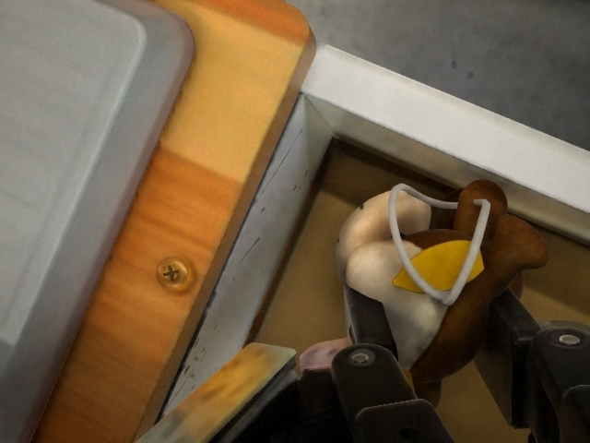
From the lens, the surface at (148, 176) is about 0.150 metres away.
From the lens, the surface at (451, 365) is about 0.152 metres away.
From the lens, the surface at (297, 102) is about 0.158 metres away.
From the lens, the surface at (312, 398) is about 0.125 metres away.
From the lens, the surface at (44, 425) is about 0.154 metres away.
From the lens, the surface at (229, 356) is about 0.216 metres away.
In this image, the depth of the surface at (162, 206) is roughly 0.150 metres.
distance from the surface at (312, 398) to the surface at (148, 176) is roughly 0.059 metres
